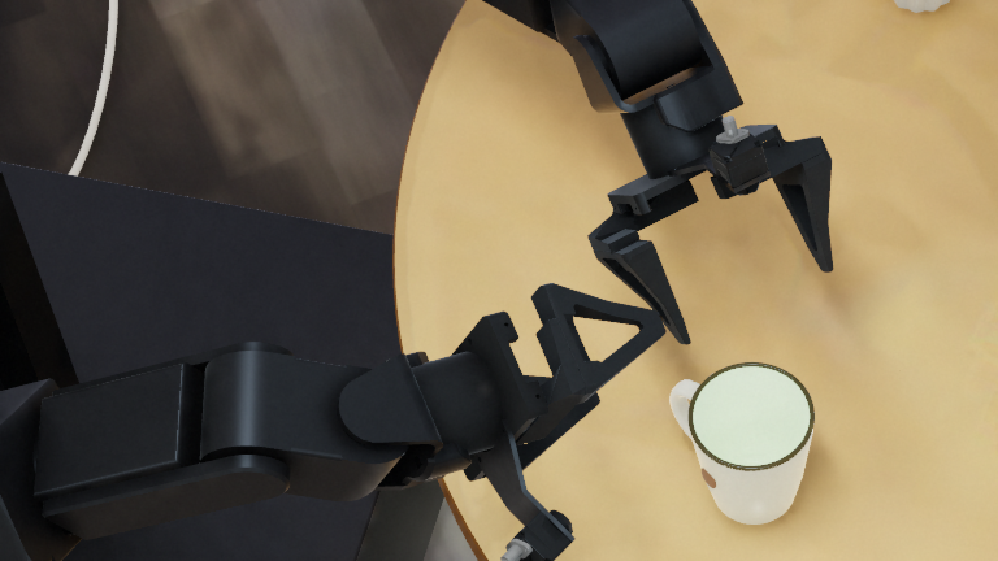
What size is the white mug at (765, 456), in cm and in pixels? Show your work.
Real size ≈ 10.1 cm
Opposite edges: (724, 367), (789, 507)
Size in pixels = √((789 − 724)² + (507 − 367)²) = 154 px
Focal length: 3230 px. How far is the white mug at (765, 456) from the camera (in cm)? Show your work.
Depth = focal length × real size ÷ size in pixels = 3230 × 10.1 ÷ 154 = 211.8 cm
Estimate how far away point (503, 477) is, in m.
1.819
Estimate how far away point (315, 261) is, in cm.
279.6
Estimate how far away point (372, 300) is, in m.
2.768
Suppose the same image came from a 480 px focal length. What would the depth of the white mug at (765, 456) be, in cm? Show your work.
Depth = focal length × real size ÷ size in pixels = 480 × 10.1 ÷ 154 = 31.5 cm
